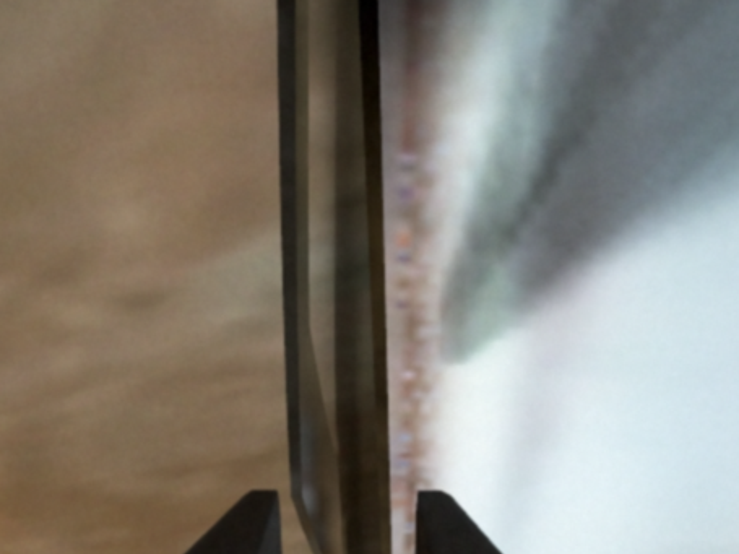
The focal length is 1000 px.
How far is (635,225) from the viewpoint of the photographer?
3.72 inches

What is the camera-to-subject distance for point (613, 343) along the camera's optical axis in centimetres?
10.8

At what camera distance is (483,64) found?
0.266 feet

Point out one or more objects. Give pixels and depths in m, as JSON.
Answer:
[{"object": "long black strip", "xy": [312, 515], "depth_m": 0.121}]

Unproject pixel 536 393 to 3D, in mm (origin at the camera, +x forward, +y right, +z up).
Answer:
(115, 19, -13)

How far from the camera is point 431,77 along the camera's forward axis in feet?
0.269

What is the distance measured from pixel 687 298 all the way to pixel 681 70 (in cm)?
2.9

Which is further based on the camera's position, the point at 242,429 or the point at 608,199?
the point at 242,429

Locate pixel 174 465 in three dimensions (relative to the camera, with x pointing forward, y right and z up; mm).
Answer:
(178, -35, -34)

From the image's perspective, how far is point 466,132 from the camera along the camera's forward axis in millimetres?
86

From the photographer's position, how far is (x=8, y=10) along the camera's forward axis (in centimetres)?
10.6

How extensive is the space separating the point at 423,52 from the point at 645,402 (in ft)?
0.183

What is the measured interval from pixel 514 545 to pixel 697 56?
84 mm

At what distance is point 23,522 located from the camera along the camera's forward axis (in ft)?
0.588

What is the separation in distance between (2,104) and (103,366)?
0.168ft

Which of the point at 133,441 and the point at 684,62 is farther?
the point at 133,441

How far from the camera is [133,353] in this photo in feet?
0.500

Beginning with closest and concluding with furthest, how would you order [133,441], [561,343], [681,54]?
[681,54]
[561,343]
[133,441]
